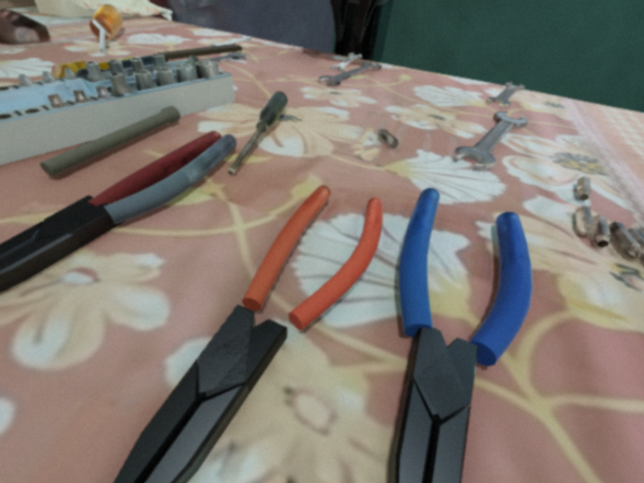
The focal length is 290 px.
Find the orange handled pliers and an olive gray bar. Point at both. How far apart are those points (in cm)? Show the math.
Orange handled pliers: pixel (222, 366), depth: about 8.6 cm
Olive gray bar: pixel (170, 118), depth: about 21.0 cm
Offset in the image plane: about 15.6 cm
Depth offset = 21.0 - 8.6 = 12.4 cm
Total distance = sqrt(offset in the image plane^2 + depth offset^2) = sqrt(15.6^2 + 12.4^2) = 19.9 cm
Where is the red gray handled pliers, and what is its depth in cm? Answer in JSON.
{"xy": [110, 208], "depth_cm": 13.0}
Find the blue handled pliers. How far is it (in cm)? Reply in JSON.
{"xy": [443, 380], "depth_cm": 8.7}
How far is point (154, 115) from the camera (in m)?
0.203
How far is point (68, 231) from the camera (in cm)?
11.9
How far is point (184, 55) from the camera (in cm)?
34.3
